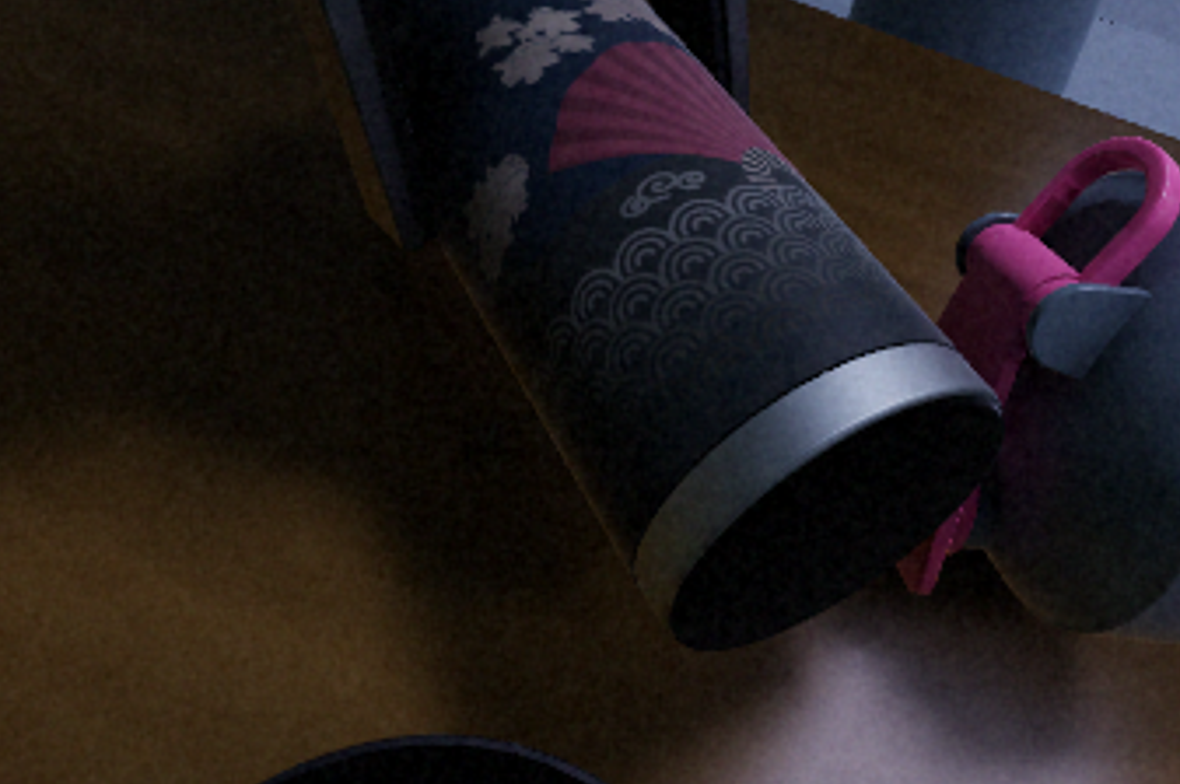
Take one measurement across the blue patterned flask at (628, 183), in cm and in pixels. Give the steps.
True size ~ 5.9 cm
Endpoints: (480, 311), (728, 98)
Apparent size = sqrt((728 - 480)**2 + (311 - 98)**2) = 327 px
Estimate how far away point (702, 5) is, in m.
0.197
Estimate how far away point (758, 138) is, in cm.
16.6
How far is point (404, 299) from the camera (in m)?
0.256
